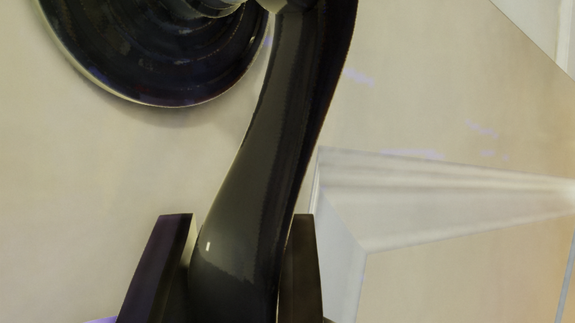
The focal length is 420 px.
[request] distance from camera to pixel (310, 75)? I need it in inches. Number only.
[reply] 2.9
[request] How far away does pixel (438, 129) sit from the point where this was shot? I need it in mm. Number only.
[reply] 231
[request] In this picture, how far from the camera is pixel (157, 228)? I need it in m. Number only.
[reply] 0.085
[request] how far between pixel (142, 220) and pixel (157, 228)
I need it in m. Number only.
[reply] 0.032
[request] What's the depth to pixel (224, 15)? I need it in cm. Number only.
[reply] 9.7
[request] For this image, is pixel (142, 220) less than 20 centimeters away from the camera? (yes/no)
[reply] Yes
